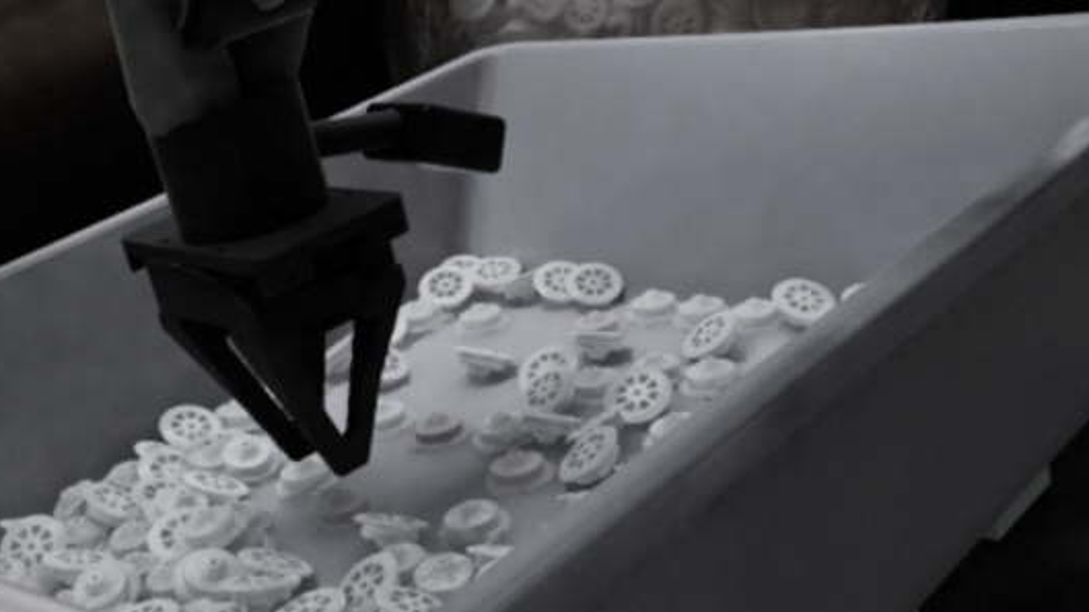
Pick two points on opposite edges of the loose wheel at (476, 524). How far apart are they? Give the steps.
Actual span: about 2.5 cm
Opposite edges: (443, 524), (510, 524)
Apparent span = 510 - 443 = 67 px
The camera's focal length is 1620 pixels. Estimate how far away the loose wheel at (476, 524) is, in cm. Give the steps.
Depth = focal length * actual span / apparent span = 1620 * 2.5 / 67 = 60.4 cm
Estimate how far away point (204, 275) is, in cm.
57.1
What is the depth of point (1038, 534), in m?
0.53
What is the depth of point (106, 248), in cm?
70.6
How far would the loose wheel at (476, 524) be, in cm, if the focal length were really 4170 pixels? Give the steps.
Depth = focal length * actual span / apparent span = 4170 * 2.5 / 67 = 155.6 cm
